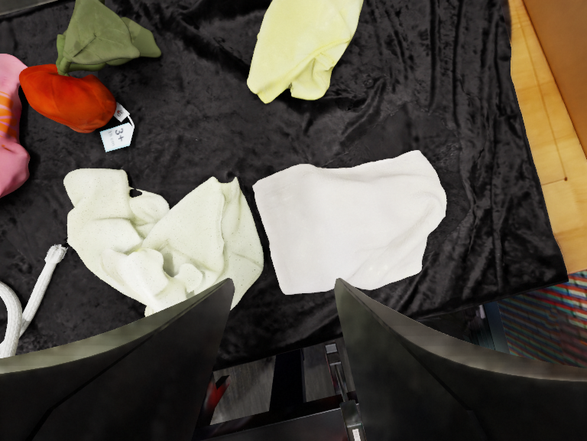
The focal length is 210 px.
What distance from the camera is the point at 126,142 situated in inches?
11.97

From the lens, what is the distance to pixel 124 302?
31.7 centimetres

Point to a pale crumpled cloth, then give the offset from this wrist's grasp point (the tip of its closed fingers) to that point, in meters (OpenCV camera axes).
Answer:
(128, 259), offset (-0.194, 0.009, 0.126)

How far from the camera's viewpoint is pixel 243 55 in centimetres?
31.2

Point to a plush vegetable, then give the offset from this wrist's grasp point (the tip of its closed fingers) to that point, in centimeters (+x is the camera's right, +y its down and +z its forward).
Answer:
(128, 40), offset (-18.4, -24.3, 11.3)

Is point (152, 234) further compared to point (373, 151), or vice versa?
point (373, 151)

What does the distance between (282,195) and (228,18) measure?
10.93 inches

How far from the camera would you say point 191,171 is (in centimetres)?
31.6

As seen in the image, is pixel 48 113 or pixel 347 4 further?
pixel 347 4

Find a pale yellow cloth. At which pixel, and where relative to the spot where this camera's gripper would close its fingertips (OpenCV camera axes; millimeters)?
(278, 66), offset (-15, -249, 161)

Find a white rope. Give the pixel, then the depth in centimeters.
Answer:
(14, 319), 29.5 centimeters

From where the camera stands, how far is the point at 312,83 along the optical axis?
29.5 cm

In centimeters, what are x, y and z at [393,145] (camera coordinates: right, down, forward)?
(15.2, -11.4, 31.6)

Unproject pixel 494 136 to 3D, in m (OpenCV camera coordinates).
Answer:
(0.307, -0.128, 0.317)

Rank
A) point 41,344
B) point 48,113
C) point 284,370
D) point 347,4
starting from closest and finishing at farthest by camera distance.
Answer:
point 48,113 → point 347,4 → point 41,344 → point 284,370

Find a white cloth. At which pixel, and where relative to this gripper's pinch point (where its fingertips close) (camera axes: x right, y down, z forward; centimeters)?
(312, 230), offset (3.3, -2.4, 17.2)

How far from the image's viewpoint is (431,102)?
0.314 meters

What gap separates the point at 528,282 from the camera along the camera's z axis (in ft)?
1.049

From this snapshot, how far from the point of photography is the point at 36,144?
12.35 inches

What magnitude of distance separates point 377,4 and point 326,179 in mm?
276

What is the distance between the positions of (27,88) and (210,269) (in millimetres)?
291

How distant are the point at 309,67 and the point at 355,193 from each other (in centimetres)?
18.6
